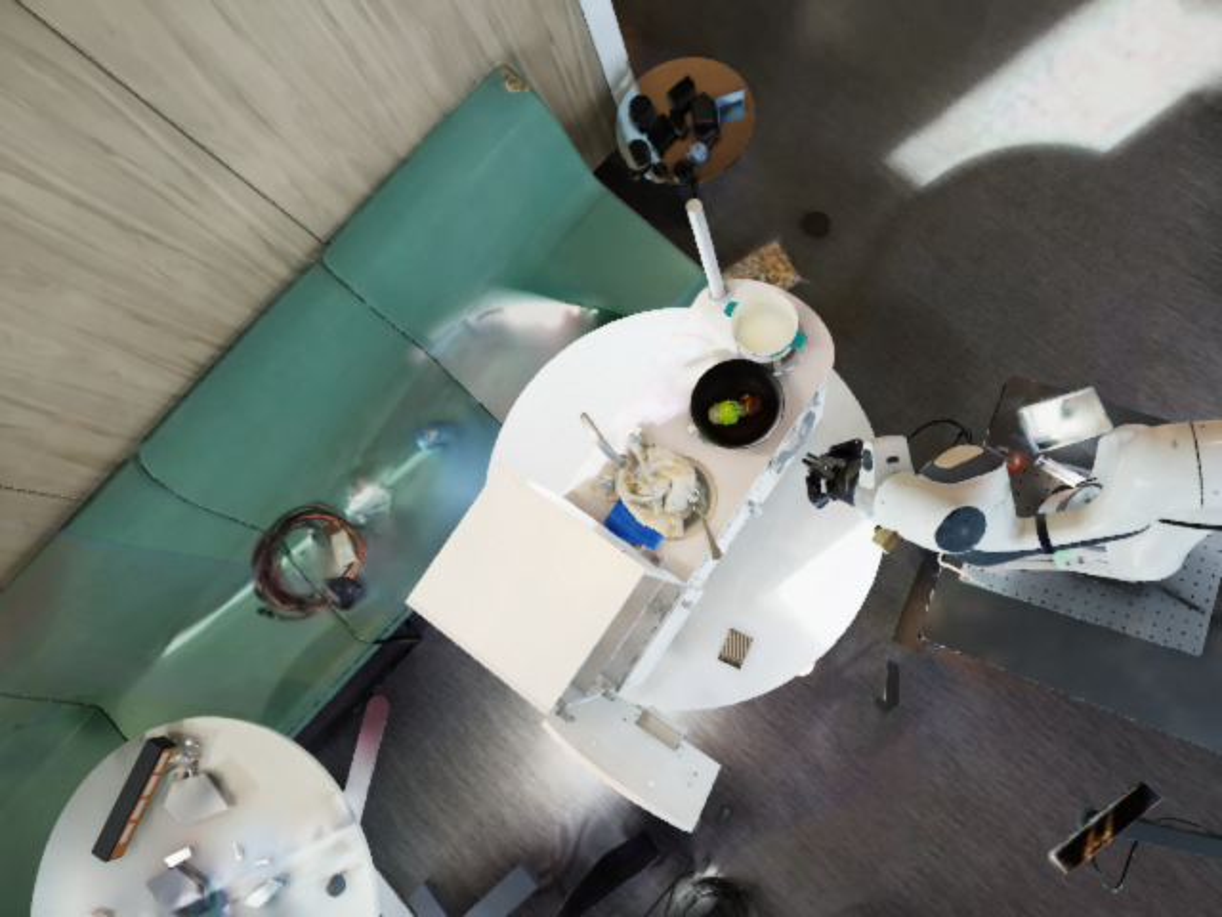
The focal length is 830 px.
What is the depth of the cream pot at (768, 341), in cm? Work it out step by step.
True size ≈ 13.2 cm
Opposite edges: (753, 294), (777, 359)
Size in the image = √((777 - 753)² + (359 - 294)²) = 69 px
Distance = focal length · true size / size in the image = 830 · 13.2 / 69 = 158.8 cm
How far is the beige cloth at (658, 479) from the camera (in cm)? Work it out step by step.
True size ≈ 15.2 cm
Opposite edges: (638, 521), (673, 451)
Size in the image = √((673 - 638)² + (521 - 451)²) = 78 px
Distance = focal length · true size / size in the image = 830 · 15.2 / 78 = 161.7 cm
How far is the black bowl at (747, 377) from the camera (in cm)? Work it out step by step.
True size ≈ 17.2 cm
Opposite edges: (691, 404), (784, 404)
Size in the image = 784 - 691 = 93 px
Distance = focal length · true size / size in the image = 830 · 17.2 / 93 = 153.5 cm
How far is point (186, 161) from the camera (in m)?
1.853
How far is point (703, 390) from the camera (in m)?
1.559
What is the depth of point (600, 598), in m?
1.203
